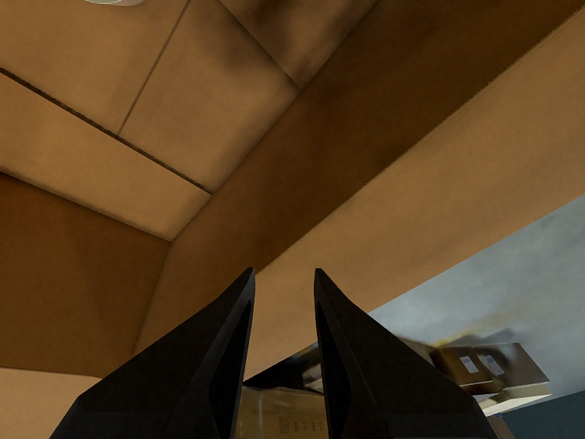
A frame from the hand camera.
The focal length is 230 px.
Taking depth into account, the spot at (x=214, y=261) and the spot at (x=162, y=68) are 250 millimetres apart.
Seen from the camera, the spot at (x=162, y=68) lies at a depth of 296 millimetres.
The distance separating the spot at (x=114, y=361) and the spot at (x=100, y=90) is roughly 349 millimetres.
Seen from the camera, the spot at (x=300, y=291) lies at a depth of 216 millimetres.
The image puts the spot at (x=214, y=261) at a depth of 267 millimetres.
From the spot at (x=191, y=161) to the spot at (x=300, y=291) it is 285 millimetres.
The camera is separated from the spot at (x=94, y=167) by 355 millimetres.
The distance from the camera to the spot at (x=114, y=361) is 302 millimetres.
